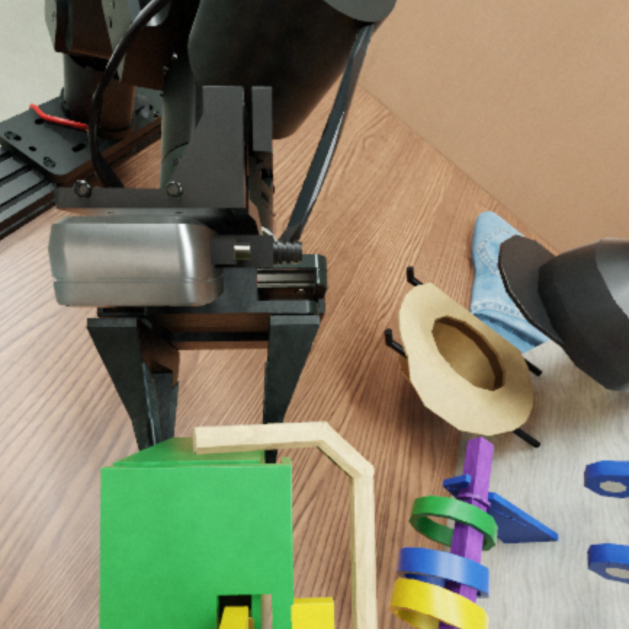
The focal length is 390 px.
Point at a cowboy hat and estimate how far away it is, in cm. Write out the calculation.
Location: (436, 336)
Opposite edges: (398, 321), (527, 419)
Size in pixels = √((527 - 398)² + (419 - 321)²) = 162 px
Physical size ≈ 15.8 cm
Depth = focal length × physical size / size in pixels = 390 × 15.8 / 162 = 38.0 cm
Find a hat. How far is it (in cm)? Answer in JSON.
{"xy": [596, 308], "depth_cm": 26.0}
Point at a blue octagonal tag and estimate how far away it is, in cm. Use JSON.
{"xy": [603, 474], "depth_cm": 23.2}
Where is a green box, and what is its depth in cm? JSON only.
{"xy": [193, 532], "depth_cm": 11.8}
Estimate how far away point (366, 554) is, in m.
0.15
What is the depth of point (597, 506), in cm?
29.3
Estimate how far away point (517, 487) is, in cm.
36.5
